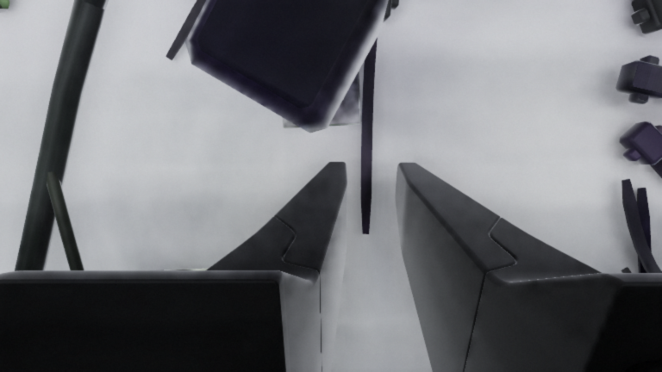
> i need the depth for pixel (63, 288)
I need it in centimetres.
3.7
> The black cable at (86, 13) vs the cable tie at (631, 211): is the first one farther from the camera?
No
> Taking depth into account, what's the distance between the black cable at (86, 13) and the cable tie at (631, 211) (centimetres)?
13.0
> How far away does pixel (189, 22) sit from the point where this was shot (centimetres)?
11.7
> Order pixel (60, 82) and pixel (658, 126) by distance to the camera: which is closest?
pixel (60, 82)
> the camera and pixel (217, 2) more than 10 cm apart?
No
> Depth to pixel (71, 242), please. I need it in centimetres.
9.0
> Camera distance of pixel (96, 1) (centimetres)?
8.4
